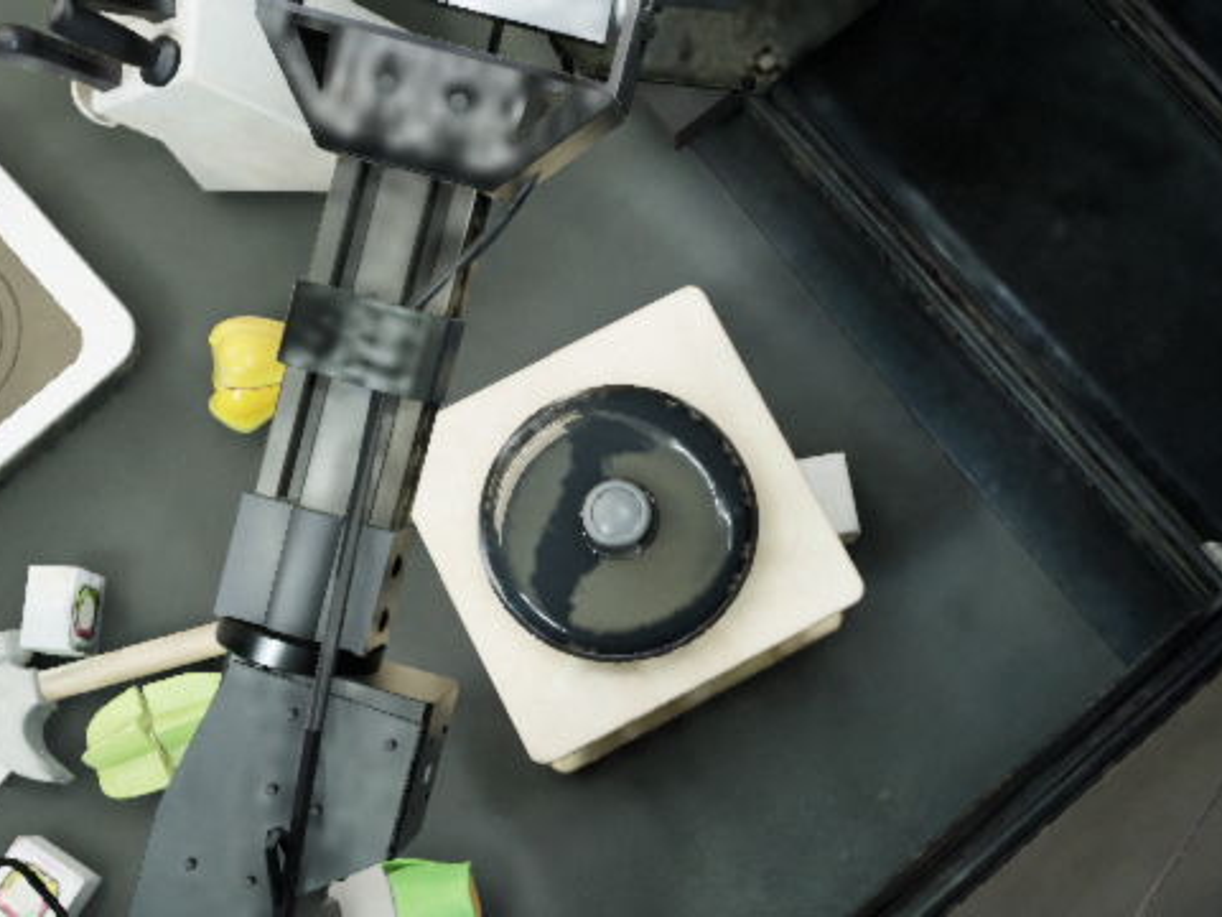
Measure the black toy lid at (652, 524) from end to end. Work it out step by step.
Actual size ≈ 11.4 cm
Edges: (476, 524), (758, 524)
Size in pixels = 758 - 476 = 282 px
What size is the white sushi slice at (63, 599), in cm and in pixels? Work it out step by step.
Actual size ≈ 4.0 cm
Edges: (57, 654), (67, 568)
Size in pixels = √((67 - 57)² + (654 - 568)²) = 87 px
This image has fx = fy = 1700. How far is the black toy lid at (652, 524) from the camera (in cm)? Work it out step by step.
Distance = focal length × actual size / size in pixels = 1700 × 11.4 / 282 = 68.7 cm
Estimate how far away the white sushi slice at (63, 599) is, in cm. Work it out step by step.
Distance = focal length × actual size / size in pixels = 1700 × 4.0 / 87 = 78.2 cm
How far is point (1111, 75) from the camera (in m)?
0.854
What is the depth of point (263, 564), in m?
0.464
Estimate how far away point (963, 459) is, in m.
0.814
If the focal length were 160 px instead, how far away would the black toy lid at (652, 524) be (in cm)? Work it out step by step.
Distance = focal length × actual size / size in pixels = 160 × 11.4 / 282 = 6.5 cm
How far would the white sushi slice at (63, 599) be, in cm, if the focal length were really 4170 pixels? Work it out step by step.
Distance = focal length × actual size / size in pixels = 4170 × 4.0 / 87 = 191.7 cm
